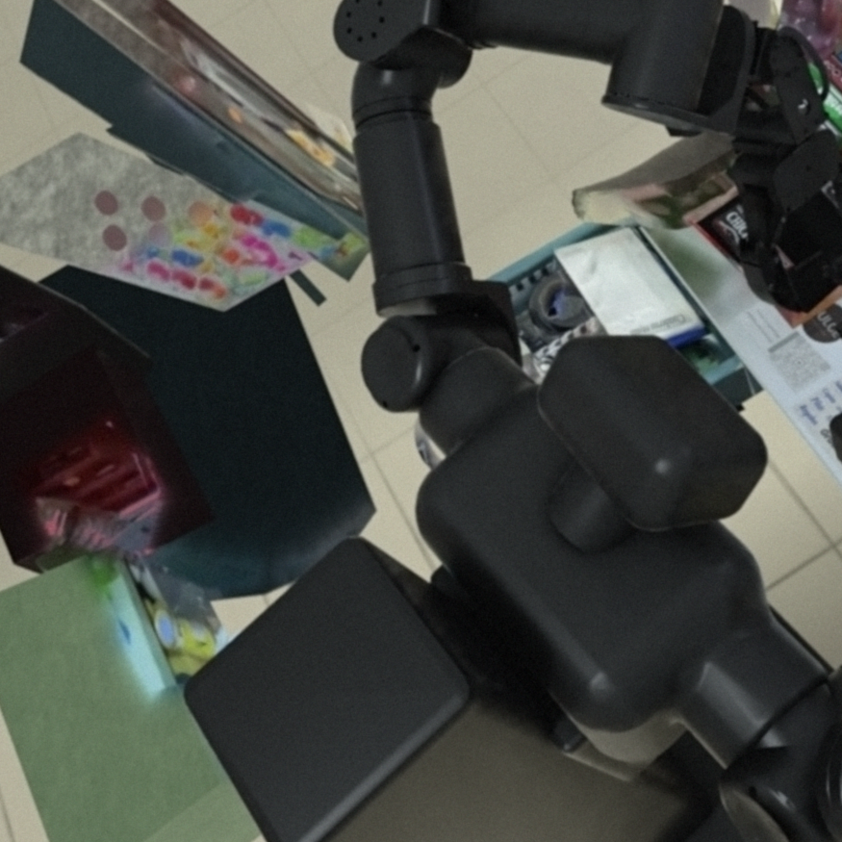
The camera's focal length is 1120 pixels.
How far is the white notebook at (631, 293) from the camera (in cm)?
138.7
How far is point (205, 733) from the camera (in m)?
0.74
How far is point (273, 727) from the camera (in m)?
0.72
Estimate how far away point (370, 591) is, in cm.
74.8
